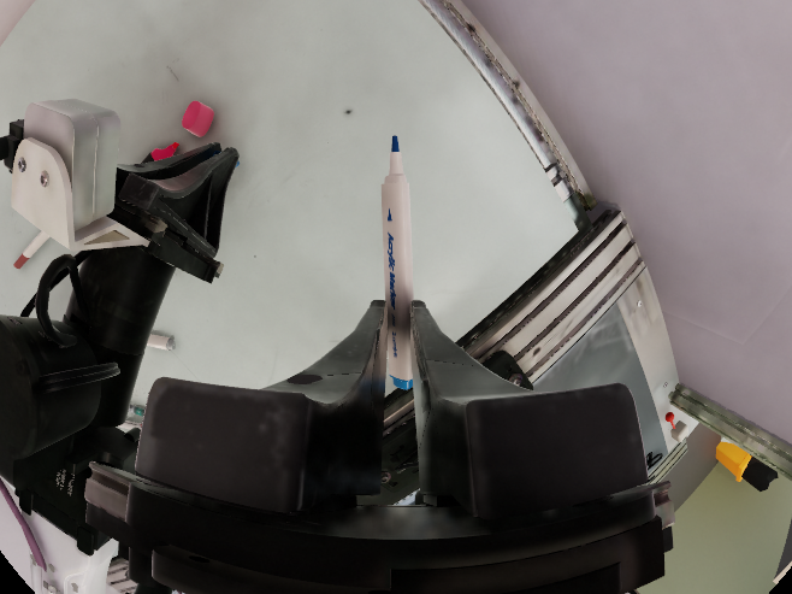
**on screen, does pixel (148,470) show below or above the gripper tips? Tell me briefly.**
In the frame, pixel (148,470) is below the gripper tips.

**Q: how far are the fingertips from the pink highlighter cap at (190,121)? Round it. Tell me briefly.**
Estimated at 0.24 m.

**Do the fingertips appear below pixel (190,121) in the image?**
Yes.

